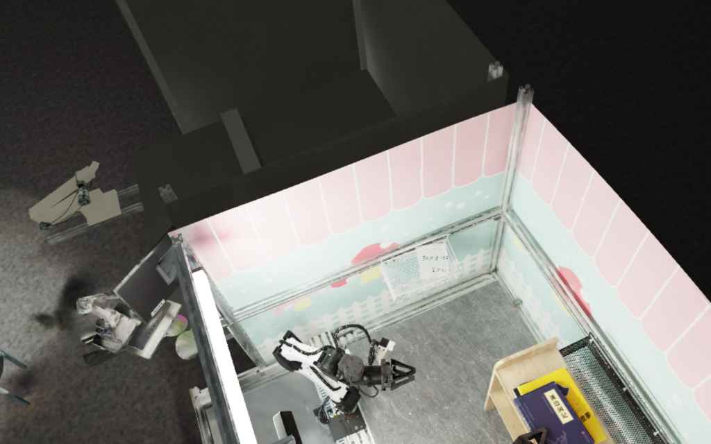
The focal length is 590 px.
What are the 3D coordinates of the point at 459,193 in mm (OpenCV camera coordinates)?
(342, -93, 1951)

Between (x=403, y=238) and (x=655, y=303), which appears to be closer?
(x=655, y=303)

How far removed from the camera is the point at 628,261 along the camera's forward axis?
5.053 ft

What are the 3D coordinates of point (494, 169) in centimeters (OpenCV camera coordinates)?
(44.8, -17.0, 191.4)

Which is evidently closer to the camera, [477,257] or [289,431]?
[289,431]

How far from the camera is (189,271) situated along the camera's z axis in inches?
58.63

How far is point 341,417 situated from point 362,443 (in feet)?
0.379

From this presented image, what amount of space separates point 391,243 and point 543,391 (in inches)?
27.08

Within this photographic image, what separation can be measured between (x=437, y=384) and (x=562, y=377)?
0.626 m

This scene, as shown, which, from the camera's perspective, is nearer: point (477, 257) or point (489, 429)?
point (489, 429)

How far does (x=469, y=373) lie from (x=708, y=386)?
3.002ft

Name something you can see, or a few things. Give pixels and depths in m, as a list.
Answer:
- dark blue book (539, 410): 1.590 m
- black wire basket (580, 345): 1.848 m
- white wire basket (433, 284): 2.009 m

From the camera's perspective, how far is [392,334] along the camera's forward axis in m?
2.323

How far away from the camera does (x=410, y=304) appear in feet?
8.000

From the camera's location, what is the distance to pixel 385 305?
238.7cm

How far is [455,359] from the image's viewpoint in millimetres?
2240

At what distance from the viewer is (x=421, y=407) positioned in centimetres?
215.6

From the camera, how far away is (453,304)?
2.366 meters
